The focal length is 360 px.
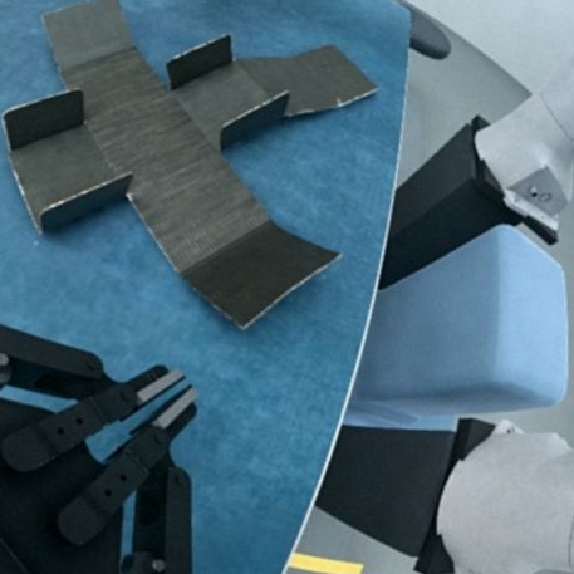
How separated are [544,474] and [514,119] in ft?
1.523

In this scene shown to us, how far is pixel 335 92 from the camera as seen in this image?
1.349ft

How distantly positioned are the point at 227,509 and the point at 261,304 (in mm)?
164

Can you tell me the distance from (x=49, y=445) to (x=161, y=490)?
51 millimetres

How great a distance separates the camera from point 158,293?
0.886 ft

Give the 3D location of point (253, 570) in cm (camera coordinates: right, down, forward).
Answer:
(-2.2, 23.3, 22.7)

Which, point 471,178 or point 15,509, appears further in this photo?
point 471,178

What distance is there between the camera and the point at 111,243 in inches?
10.50

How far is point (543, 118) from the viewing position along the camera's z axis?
369 millimetres

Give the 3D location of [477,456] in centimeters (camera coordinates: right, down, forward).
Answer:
(19.2, 17.2, 29.7)

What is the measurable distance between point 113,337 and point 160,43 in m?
0.358

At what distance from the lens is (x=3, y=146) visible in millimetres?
248

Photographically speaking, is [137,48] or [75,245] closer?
[75,245]

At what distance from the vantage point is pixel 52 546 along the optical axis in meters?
0.068

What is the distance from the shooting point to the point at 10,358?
97 mm

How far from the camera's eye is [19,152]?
242 mm

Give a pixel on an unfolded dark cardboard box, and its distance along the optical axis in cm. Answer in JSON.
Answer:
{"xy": [111, 103], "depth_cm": 29.9}

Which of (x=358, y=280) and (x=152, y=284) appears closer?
(x=152, y=284)
